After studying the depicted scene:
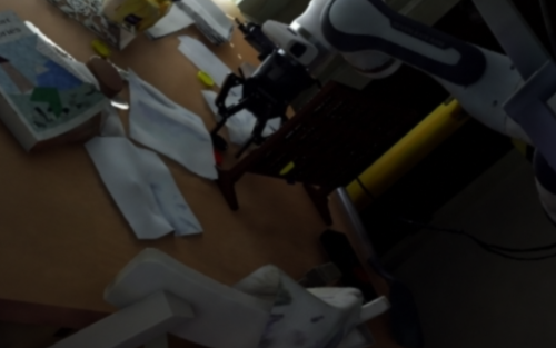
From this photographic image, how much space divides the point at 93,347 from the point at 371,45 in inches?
24.75

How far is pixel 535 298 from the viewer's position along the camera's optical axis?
324.1cm

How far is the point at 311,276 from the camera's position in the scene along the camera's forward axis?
1.460 m

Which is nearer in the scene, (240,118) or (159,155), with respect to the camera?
(159,155)

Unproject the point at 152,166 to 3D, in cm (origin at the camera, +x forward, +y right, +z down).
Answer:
(143.8, -17.6, -1.1)

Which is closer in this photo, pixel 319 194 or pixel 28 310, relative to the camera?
pixel 28 310

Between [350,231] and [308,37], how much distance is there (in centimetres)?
39.2

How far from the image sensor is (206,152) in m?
1.565

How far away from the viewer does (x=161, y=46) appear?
174.0 cm

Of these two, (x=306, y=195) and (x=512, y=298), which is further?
(x=512, y=298)

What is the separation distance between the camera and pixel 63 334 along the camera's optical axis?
46.64 inches

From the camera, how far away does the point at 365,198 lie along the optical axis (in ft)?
7.286

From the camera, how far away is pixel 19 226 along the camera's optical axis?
115.1 cm

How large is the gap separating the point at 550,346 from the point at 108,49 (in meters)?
2.092

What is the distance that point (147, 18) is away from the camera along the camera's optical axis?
5.279 ft

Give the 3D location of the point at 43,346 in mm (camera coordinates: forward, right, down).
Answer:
(1188, -270, 199)

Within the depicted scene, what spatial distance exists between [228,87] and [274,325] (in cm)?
61.1
